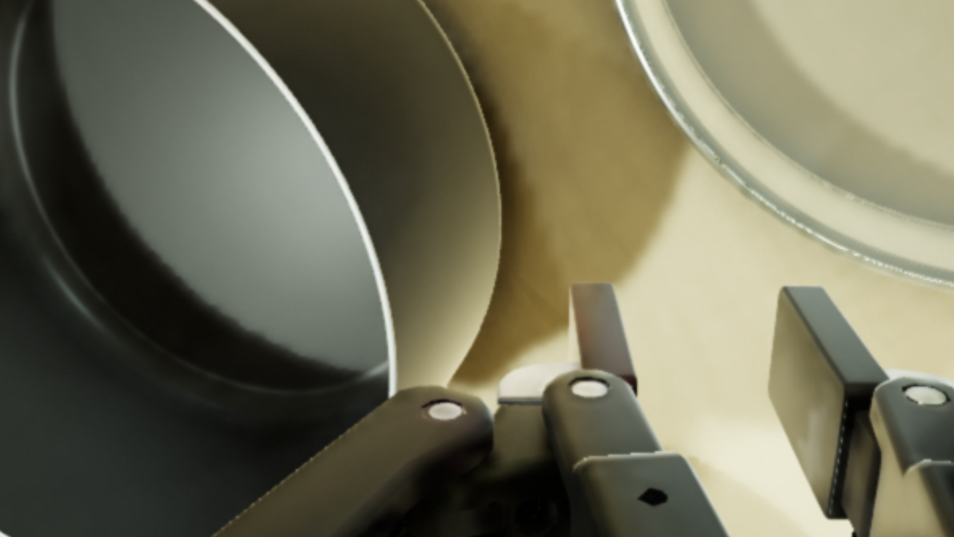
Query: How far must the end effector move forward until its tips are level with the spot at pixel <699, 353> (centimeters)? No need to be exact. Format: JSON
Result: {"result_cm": 12}
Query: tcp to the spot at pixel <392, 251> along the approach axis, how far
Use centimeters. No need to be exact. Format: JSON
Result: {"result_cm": 6}
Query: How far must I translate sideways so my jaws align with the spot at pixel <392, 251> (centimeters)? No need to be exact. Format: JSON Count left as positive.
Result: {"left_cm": 6}
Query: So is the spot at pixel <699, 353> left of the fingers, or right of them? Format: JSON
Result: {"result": "right"}
